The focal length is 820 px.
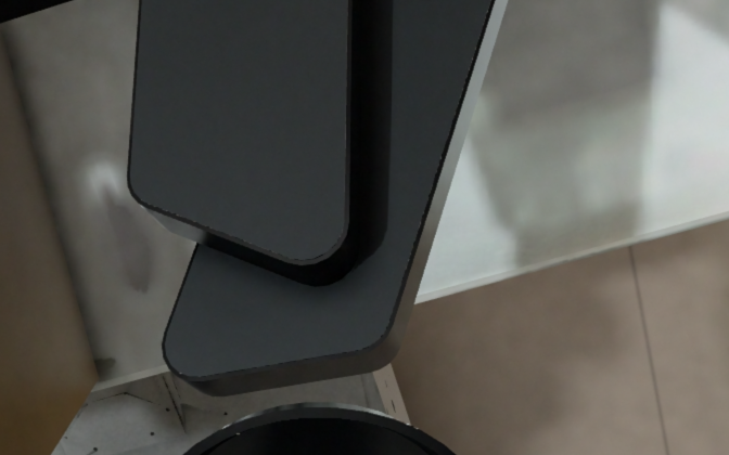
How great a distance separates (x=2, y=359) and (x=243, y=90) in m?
0.142

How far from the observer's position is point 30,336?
0.230m

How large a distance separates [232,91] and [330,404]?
44 mm

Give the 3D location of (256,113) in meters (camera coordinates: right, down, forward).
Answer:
(-0.014, -0.015, 0.108)

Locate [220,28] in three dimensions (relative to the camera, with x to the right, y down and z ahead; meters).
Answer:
(-0.020, -0.028, 0.114)

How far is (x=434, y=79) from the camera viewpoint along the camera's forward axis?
0.390ft

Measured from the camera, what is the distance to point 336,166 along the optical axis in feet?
0.340

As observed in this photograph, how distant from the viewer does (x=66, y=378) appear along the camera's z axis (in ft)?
0.817

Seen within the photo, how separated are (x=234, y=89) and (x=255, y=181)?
0.014 metres

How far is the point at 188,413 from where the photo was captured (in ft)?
2.509

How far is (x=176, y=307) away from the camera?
111 mm

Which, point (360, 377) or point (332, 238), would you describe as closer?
point (332, 238)

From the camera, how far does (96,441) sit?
2.525 ft

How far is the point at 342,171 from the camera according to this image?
10.3 cm

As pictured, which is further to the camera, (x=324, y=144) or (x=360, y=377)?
(x=360, y=377)

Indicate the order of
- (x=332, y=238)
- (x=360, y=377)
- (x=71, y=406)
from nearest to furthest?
(x=332, y=238) → (x=71, y=406) → (x=360, y=377)

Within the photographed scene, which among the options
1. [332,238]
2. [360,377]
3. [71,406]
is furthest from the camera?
[360,377]

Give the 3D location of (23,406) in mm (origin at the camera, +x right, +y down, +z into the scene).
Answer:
(-94, 50, 219)

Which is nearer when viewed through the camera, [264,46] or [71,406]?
[264,46]

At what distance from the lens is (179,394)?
75.7cm

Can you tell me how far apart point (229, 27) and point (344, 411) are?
55 mm

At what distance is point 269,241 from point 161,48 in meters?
0.034

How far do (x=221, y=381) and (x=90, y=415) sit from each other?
2.351 ft
